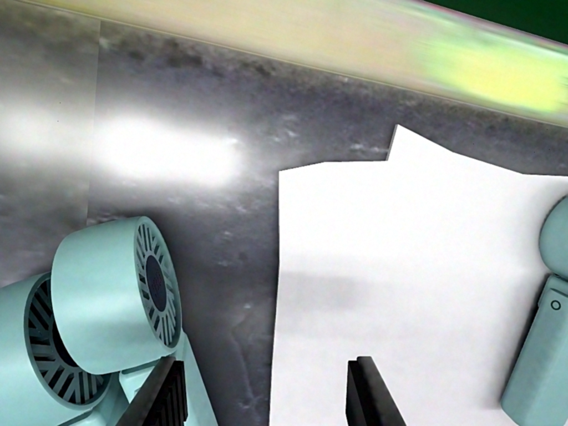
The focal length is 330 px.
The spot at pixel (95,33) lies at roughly 0.162 meters from the camera.
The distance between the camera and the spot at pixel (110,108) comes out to 0.169 meters.
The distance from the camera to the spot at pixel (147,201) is 0.182 meters.
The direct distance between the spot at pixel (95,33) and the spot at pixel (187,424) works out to 0.196 meters.
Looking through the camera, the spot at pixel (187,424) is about 0.158 meters away.
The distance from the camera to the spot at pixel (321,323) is 0.213 meters.
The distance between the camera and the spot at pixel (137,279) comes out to 0.126 meters.
